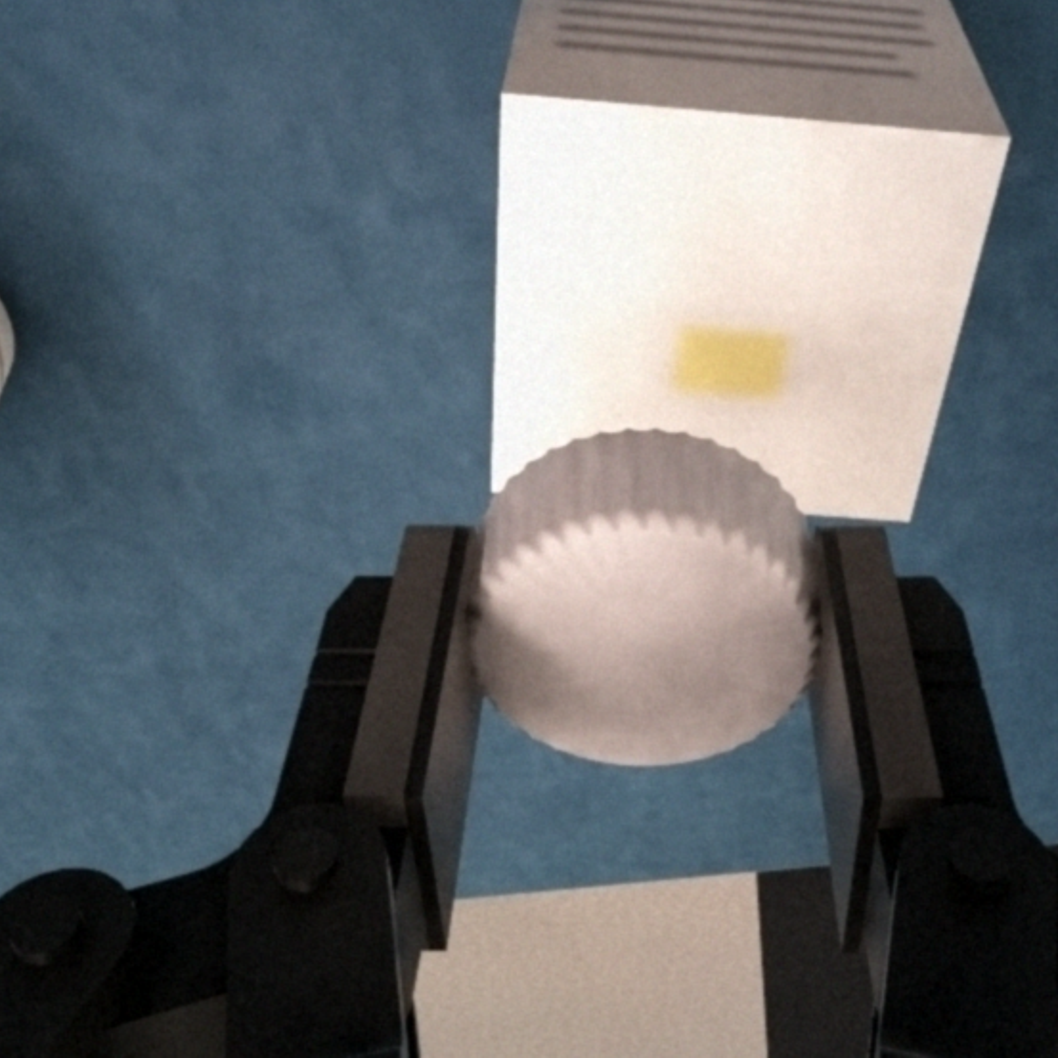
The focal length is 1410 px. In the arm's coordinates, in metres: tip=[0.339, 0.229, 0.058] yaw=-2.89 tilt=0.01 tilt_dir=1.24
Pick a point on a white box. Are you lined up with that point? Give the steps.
White box: at (705, 125)
Where the gripper would land: (649, 340)
Offset right in the image: about 0.007 m
Offset up in the image: about 0.031 m
Image right, in the arm's axes = (cos(yaw), sin(yaw)) = (cos(-2.89), sin(-2.89)) = (-0.969, -0.249)
Image up, in the arm's axes = (-sin(yaw), cos(yaw)) = (0.249, -0.969)
Move = offset right * image right + offset up * image up = 0.007 * (-0.969, -0.249) + 0.031 * (0.249, -0.969) = (0.001, -0.032) m
Target = tip + move = (0.339, 0.229) + (0.001, -0.032) = (0.340, 0.197) m
Distance to move = sqrt(0.001^2 + (-0.032)^2) = 0.032 m
Lined up (within 0.02 m)? 0.032 >= 0.02, so no
